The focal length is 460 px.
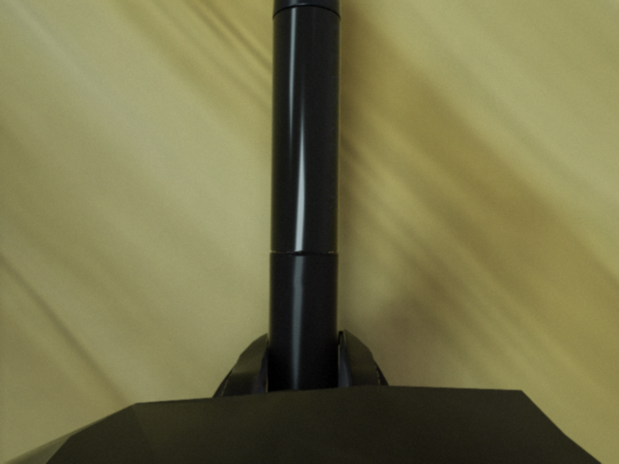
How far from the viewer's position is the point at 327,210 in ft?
0.37

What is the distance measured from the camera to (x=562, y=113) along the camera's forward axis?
6.50 inches

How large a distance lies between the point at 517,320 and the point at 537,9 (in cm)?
11.3

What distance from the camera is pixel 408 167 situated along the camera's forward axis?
0.16 meters

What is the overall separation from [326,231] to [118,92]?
0.329 feet

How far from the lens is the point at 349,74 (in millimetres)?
165

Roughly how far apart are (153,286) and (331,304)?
0.239 feet

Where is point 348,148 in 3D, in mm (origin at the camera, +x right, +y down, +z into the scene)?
(14, -29, 163)

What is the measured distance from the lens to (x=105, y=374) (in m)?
0.15

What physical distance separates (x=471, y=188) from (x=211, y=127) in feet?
0.31

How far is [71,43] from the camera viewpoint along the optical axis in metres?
0.16

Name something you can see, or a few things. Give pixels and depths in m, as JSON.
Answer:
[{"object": "black marker pen", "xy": [305, 64], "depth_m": 0.112}]

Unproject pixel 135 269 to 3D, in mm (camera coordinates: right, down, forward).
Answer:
(-60, 13, 158)

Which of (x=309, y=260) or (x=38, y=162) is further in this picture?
(x=38, y=162)

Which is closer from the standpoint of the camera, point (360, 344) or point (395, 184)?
point (360, 344)

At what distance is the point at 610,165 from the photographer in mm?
164

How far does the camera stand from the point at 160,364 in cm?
15.5
